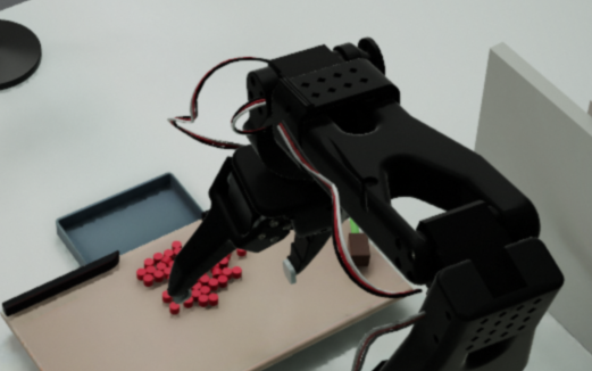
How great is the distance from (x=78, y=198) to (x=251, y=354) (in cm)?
17.7

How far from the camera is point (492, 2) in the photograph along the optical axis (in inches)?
44.06

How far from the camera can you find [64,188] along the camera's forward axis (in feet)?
3.171

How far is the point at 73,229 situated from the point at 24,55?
16.5 centimetres

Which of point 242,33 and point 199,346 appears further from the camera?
point 242,33

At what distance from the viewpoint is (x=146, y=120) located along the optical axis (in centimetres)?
101.5

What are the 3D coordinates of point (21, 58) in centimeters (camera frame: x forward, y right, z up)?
(104.2, -19.0, 8.8)

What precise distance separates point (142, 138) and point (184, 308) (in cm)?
16.6

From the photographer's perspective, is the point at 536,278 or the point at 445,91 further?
the point at 445,91

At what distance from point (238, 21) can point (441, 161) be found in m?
0.472

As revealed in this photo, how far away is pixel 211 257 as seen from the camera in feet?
2.576

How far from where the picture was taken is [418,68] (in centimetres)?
106.3

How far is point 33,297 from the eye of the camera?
0.870 m

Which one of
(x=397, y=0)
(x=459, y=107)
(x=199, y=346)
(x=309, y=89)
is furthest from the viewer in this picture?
(x=397, y=0)

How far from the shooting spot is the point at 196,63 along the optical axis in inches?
41.65

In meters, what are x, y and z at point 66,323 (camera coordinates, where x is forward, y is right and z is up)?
(0.866, -0.132, -0.079)

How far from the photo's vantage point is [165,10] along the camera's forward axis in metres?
1.097

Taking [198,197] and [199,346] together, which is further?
[198,197]

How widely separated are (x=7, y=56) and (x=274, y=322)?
0.302m

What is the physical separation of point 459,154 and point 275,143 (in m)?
0.110

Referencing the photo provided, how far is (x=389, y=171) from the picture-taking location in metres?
0.648

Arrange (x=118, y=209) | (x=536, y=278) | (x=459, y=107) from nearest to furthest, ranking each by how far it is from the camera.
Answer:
(x=536, y=278)
(x=118, y=209)
(x=459, y=107)

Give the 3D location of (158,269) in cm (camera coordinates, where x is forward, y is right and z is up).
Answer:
(89.1, -8.1, -4.9)
